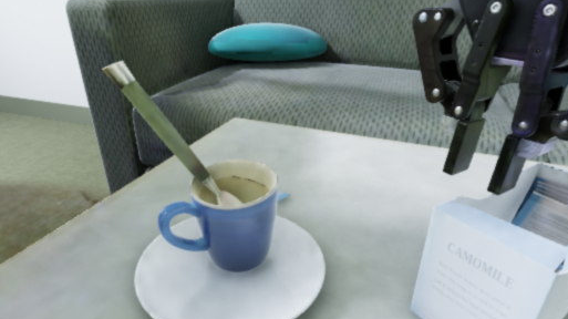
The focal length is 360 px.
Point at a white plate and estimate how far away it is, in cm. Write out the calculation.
Position in the image: (197, 309)
Endpoints: (137, 297), (324, 266)
Apparent size = √((324 - 137)² + (297 - 266)²) = 190 px
Physical size ≈ 13.4 cm
Depth = focal length · physical size / apparent size = 360 · 13.4 / 190 = 25.4 cm
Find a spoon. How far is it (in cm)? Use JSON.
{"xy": [135, 96], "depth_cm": 24.3}
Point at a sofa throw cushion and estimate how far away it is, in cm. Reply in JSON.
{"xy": [298, 40], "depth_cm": 93.6}
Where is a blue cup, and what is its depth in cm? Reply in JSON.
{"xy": [255, 222], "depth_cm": 24.7}
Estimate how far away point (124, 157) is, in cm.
87.0
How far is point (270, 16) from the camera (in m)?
1.07
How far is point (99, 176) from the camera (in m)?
1.44
